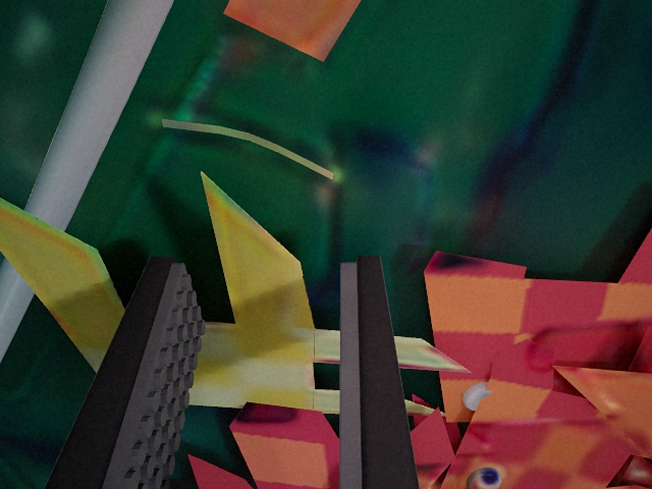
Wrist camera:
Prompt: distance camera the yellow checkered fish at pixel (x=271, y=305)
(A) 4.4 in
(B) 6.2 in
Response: A

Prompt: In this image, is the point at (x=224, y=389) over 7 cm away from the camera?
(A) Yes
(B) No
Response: A

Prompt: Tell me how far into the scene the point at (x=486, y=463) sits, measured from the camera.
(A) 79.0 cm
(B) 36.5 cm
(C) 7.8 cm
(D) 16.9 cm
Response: D

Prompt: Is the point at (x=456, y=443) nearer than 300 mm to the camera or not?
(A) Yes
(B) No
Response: A

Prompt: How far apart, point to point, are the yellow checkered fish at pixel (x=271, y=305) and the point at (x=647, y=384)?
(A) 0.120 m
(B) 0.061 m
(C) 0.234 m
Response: A

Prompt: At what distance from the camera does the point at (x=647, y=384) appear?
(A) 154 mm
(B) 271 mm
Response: A

